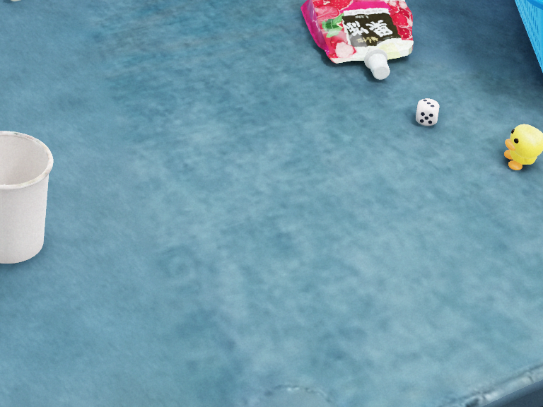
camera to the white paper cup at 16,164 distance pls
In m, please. 1.39
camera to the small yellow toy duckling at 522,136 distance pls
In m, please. 1.50
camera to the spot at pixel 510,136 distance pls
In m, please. 1.55
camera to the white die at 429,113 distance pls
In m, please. 1.55
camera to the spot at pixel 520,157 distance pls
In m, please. 1.51
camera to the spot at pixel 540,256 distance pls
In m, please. 1.42
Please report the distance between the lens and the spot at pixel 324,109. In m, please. 1.57
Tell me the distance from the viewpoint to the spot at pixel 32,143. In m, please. 1.38
